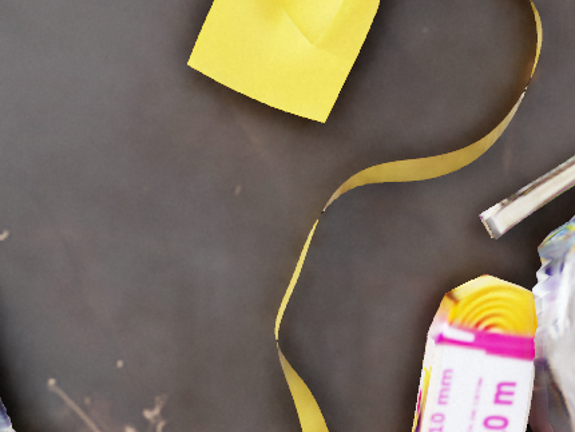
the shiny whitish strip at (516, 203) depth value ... 16.6 cm
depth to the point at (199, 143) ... 16.2 cm
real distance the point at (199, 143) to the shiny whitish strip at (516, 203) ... 8.8 cm
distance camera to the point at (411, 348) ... 17.3 cm
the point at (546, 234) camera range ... 17.1 cm
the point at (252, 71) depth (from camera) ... 15.4 cm
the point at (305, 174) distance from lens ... 16.5 cm
